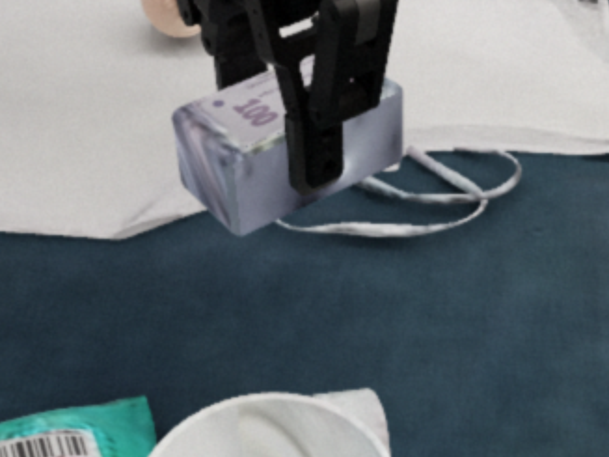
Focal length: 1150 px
In this photo, of the surface at (179, 34) and the surface at (162, 415), the one closer to the camera is the surface at (162, 415).
Of the two, the surface at (414, 34) and the surface at (561, 323), the one nearest the camera is the surface at (561, 323).
Seen from the camera, of the surface at (88, 209) and the surface at (278, 185) the further one is the surface at (88, 209).
Looking through the camera, the surface at (196, 178) is about 475 millimetres away.
From the surface at (179, 34) to the surface at (196, 178) it is 258 millimetres.
